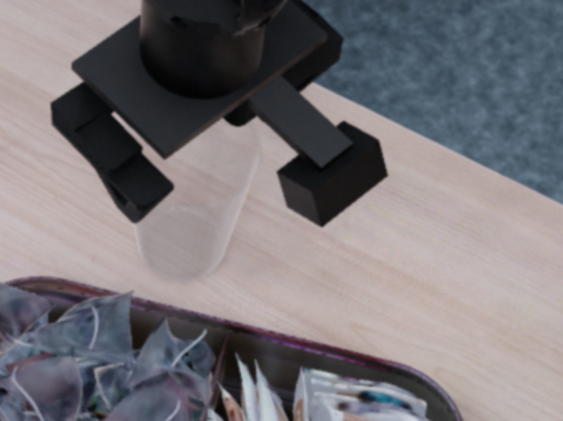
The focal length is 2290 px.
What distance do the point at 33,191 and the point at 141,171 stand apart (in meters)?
0.179

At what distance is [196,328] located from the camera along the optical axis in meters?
1.135

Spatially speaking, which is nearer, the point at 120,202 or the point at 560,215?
the point at 120,202

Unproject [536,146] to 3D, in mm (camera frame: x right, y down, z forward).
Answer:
(222, -56, 2002)

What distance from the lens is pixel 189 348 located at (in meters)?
1.120

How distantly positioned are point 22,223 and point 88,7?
5.74 inches

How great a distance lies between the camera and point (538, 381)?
1.191 metres

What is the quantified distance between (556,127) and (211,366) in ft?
3.101

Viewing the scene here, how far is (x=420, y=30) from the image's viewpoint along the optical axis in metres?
2.058

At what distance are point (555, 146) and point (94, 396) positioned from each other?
3.140 ft

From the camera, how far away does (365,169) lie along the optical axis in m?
1.035

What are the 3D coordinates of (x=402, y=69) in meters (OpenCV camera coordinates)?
(0.108, -0.125, 2.035)

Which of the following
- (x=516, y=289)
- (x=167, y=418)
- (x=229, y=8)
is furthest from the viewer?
(x=516, y=289)

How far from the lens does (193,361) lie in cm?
112.2

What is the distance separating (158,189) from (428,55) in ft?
3.316

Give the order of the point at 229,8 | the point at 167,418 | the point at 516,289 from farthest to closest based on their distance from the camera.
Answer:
the point at 516,289 → the point at 167,418 → the point at 229,8

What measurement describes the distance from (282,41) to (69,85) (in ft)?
0.745

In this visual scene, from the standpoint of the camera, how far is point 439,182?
1250 millimetres

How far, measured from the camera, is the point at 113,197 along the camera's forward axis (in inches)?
44.31

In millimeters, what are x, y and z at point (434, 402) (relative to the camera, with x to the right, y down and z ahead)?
(75, 94, 1124)

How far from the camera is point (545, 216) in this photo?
1.243 metres

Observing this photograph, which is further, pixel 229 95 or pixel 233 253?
pixel 233 253

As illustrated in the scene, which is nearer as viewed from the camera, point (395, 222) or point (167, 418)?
point (167, 418)
